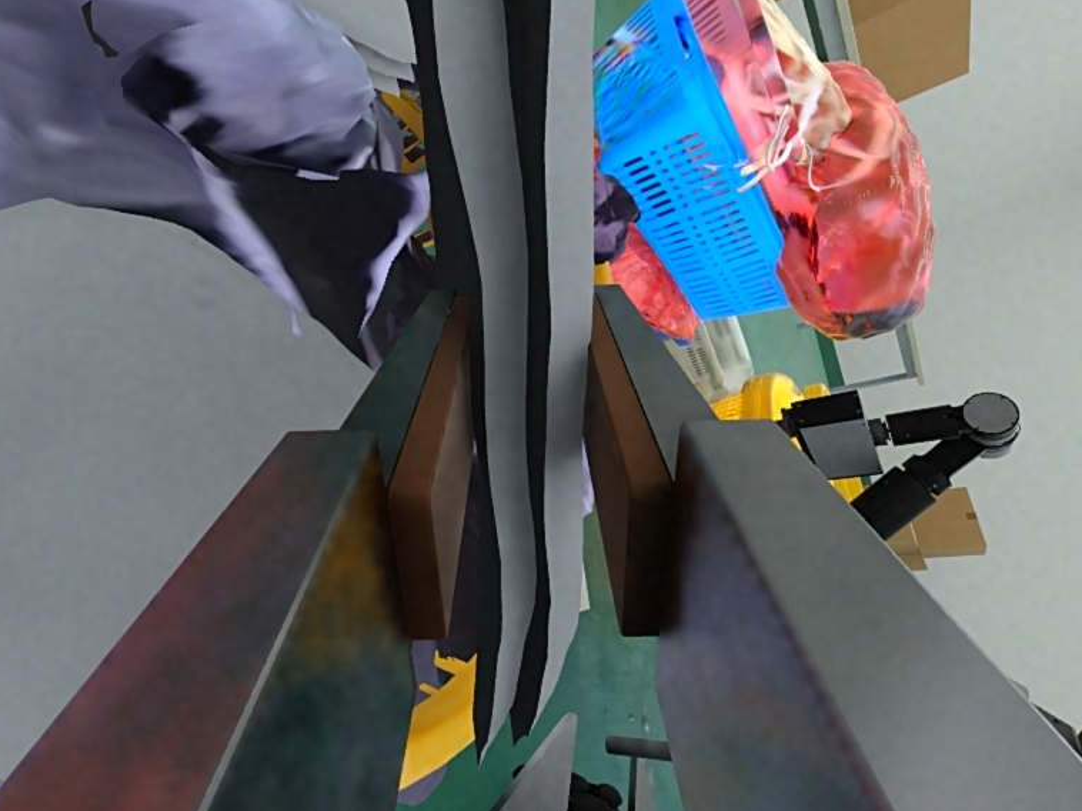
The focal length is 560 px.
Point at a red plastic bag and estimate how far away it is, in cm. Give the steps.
Position in the image: (885, 252)
Edge pixels: (855, 64), (855, 338)
Apparent span = 338 − 64 = 274 px
Real span ≈ 39.0 cm
Depth = focal length × real span ÷ apparent span = 560 × 39.0 ÷ 274 = 79.7 cm
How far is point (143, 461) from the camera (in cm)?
14.5
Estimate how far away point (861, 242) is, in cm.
72.9
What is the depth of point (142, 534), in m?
0.140
